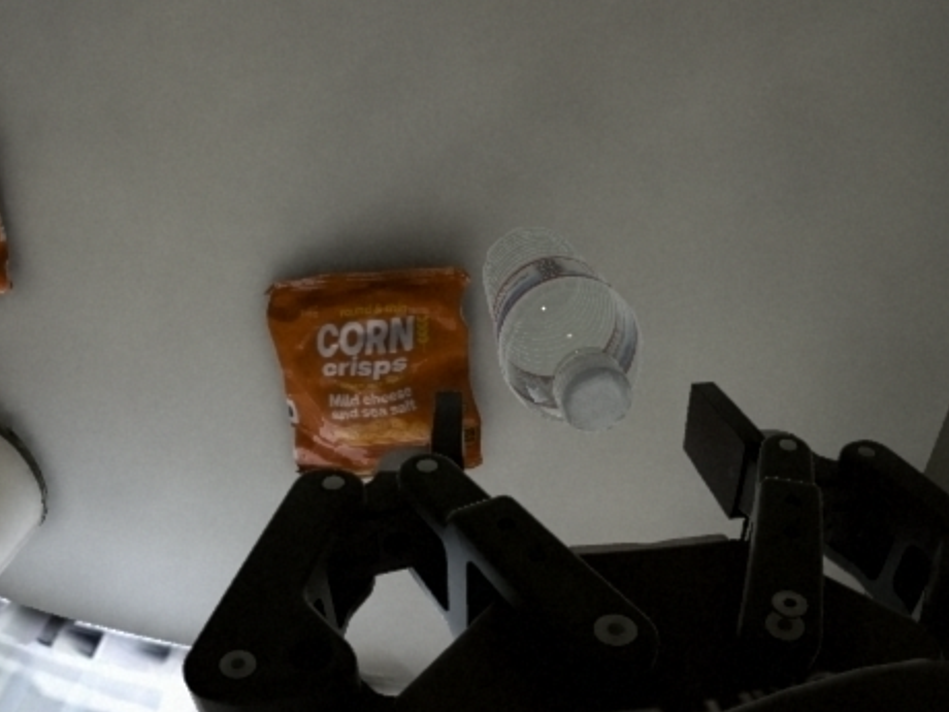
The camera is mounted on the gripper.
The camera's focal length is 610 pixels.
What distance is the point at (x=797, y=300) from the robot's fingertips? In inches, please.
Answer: roughly 13.2 in
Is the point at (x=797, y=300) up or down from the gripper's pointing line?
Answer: down
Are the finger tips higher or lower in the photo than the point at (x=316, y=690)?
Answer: higher
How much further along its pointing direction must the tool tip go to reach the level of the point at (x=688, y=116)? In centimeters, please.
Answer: roughly 24.1 cm
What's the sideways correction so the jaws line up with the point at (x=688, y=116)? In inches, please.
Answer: 4.8 in right
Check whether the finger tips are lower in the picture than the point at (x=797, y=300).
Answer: yes
